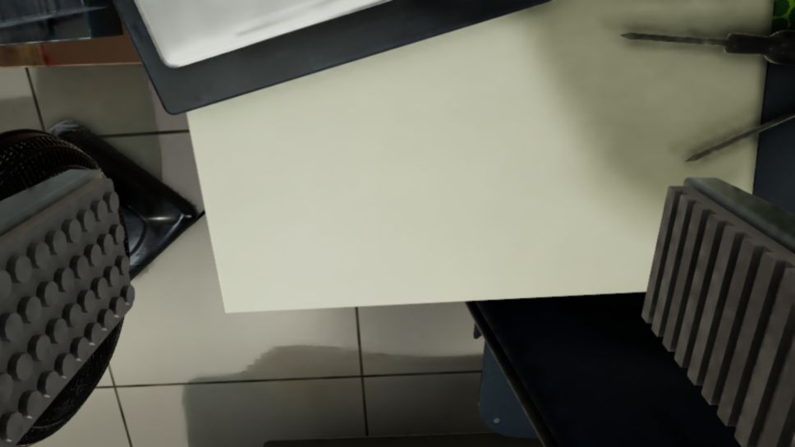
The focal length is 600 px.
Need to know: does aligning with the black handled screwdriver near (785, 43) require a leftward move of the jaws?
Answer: No.
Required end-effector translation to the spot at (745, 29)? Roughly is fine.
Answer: 22 cm to the right, 2 cm up, 30 cm forward.
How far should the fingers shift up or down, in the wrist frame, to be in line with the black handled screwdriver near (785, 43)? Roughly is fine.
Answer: 1 cm up.
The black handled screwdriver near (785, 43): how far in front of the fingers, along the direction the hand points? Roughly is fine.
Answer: 28 cm.
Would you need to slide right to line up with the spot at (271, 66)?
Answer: No.
